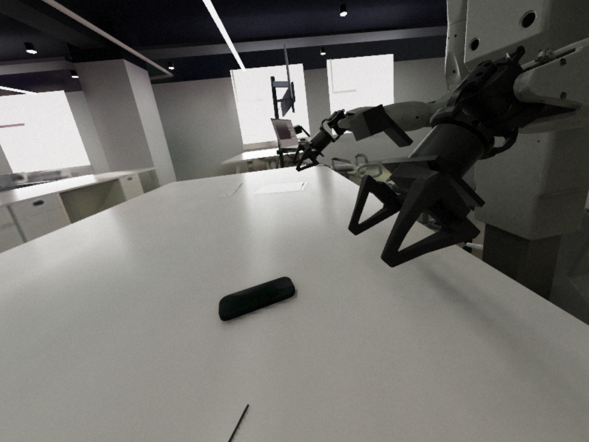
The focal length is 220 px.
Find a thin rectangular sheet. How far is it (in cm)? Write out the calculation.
Location: (294, 187)
Opposite edges: (257, 189), (305, 185)
Apparent size = sqrt((305 - 257)^2 + (189 - 185)^2) = 48 px
Actual size: about 24.3 cm
Distance = focal length * actual size / apparent size = 220 * 24.3 / 48 = 111.4 cm
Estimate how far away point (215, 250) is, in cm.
51.1
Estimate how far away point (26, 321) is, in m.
0.349
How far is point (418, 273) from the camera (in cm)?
35.2
